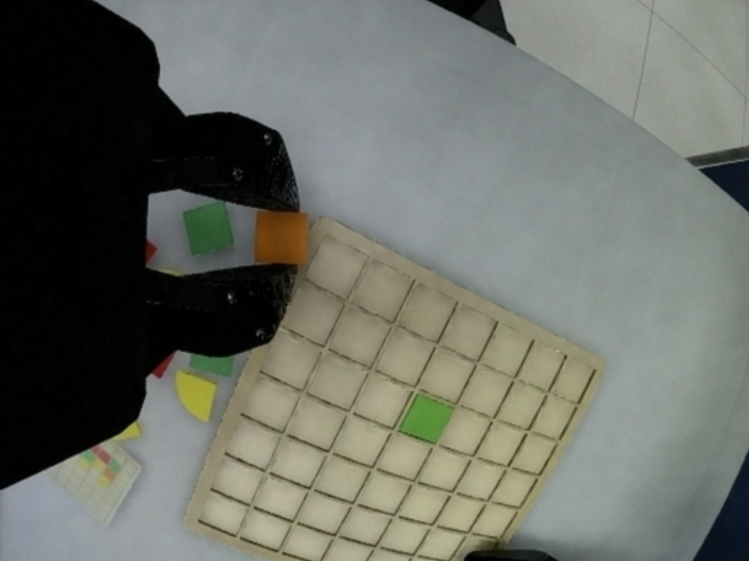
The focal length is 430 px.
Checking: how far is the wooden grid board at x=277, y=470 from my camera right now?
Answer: roughly 220 mm
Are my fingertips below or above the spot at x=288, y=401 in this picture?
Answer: above
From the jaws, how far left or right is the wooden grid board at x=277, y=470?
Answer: left: 24 mm
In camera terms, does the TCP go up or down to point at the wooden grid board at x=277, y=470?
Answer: down
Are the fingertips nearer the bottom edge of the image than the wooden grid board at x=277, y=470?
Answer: no
